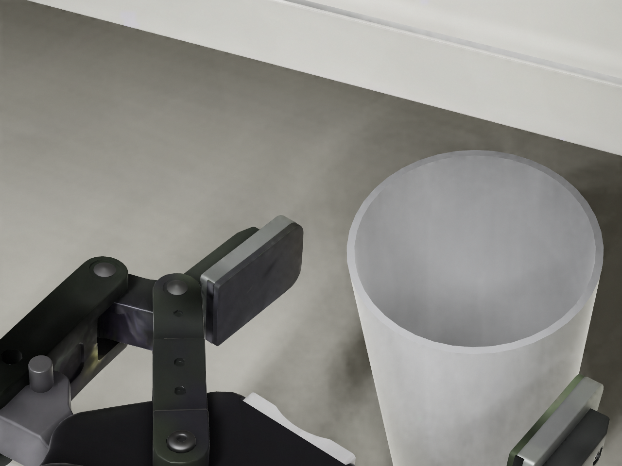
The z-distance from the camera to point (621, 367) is 48.0 centimeters.
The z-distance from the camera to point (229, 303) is 37.5 centimeters.
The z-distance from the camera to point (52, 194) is 54.9 centimeters.
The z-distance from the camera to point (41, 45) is 60.0 centimeters.
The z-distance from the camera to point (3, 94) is 58.5 centimeters.
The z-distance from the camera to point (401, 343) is 36.3 centimeters.
